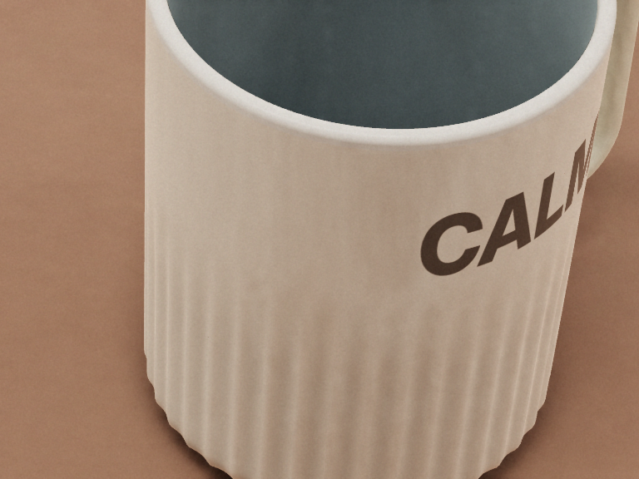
Query: Would the point at 406,27 be more than 1000 mm from the camera in this shot?
Result: no
Query: What's the distance to the point at 428,112 from the camera position?
Result: That's 647 mm.
Query: The point at 111,0 — depth?
Result: Around 725 mm.
Query: How much farther away does the point at 26,198 sit than the point at 303,217?
Result: 111 mm farther.
Query: Could you tell me how far apart the point at 26,198 and the point at 406,27 really are?
Result: About 91 mm, straight-line.
Query: Tell me the distance between the point at 79,376 and the point at 407,190.
Result: I'd say 107 mm.
Query: How far away from the viewer does the point at 407,190 sit?
Result: It's roughly 563 mm from the lens.
Query: how far away is the point at 79,376 from the camera in this shot
Result: Its depth is about 646 mm.
